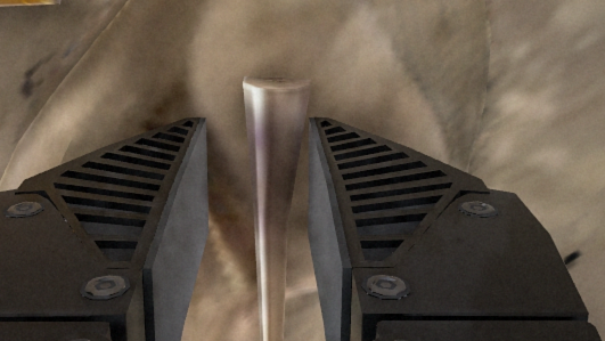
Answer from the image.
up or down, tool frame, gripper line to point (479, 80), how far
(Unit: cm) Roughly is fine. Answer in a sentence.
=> In the end effector's frame, point (479, 80)'s up/down displacement from the approach line is 2 centimeters up.
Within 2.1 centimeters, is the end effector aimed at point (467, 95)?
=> No.
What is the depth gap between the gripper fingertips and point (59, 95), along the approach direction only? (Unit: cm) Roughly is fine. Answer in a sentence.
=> Looking down the gripper's axis, the fingertips are behind point (59, 95) by 1 centimeter.
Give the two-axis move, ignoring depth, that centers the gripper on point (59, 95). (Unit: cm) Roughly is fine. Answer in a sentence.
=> The planar move that aligns the end effector with point (59, 95) is 5 centimeters to the left and 2 centimeters up.
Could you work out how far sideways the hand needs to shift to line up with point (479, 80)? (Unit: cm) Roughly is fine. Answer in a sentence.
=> The arm's lateral step to align the jaws with point (479, 80) is 5 centimeters to the right.
